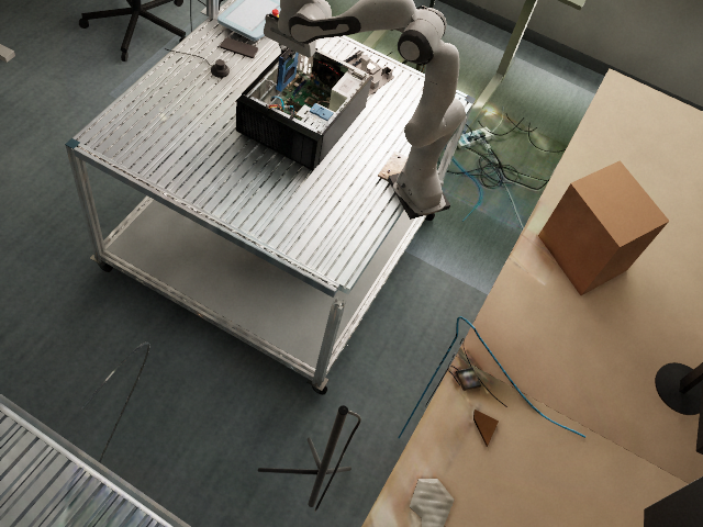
Between the dark rounded rectangular slab at 245,52 and the brown flat polygon at 482,421, the one that comes first in depth is the brown flat polygon.
Between the point at 352,149 and the small dark square electronics at 465,378, the more distant from the lens is the point at 352,149.
The dark rounded rectangular slab at 245,52 and the point at 642,372 are 2.04 metres apart.
The point at 642,372 sits 2.63 metres from the camera.
